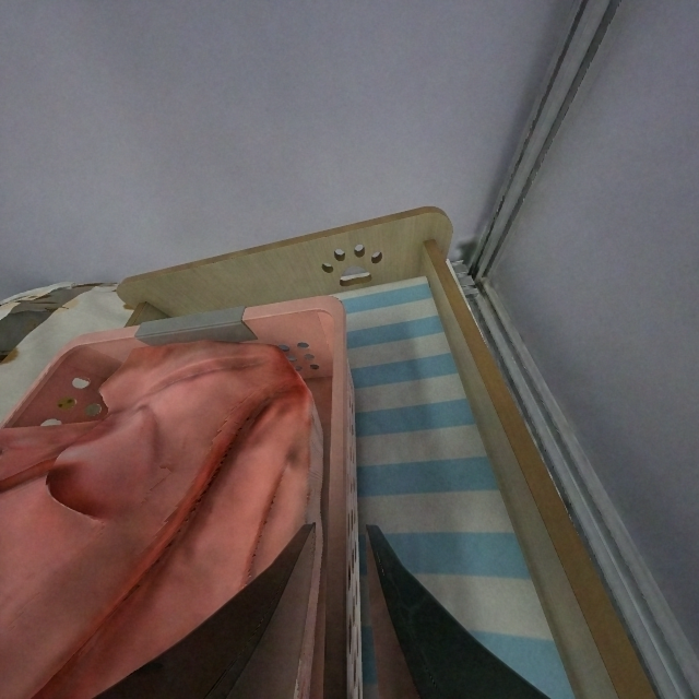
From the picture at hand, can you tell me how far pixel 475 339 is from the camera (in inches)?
5.69

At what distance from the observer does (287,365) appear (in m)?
0.127

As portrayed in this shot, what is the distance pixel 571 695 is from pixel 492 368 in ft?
0.480

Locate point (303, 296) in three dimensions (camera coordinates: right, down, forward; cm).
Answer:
(-6.0, -6.9, 26.3)

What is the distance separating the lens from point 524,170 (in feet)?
0.765

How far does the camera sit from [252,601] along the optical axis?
0.152 feet

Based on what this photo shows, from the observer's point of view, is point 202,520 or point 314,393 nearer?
point 202,520

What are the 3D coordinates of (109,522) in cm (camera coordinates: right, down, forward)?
(-8.2, 5.9, 6.9)

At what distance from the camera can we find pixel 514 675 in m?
0.030

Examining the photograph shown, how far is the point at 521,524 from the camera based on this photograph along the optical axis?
0.375 ft

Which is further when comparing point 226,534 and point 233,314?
point 233,314

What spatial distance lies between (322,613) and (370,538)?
85 mm

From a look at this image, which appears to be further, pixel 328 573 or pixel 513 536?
pixel 513 536

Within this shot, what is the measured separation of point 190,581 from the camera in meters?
0.093

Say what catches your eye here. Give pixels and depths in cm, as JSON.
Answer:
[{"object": "pink plastic basket", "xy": [339, 437], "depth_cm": 8.0}]

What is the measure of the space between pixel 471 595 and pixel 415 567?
3.0cm

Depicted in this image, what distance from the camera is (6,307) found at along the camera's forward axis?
264 millimetres

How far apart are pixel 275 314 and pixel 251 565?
0.428 ft
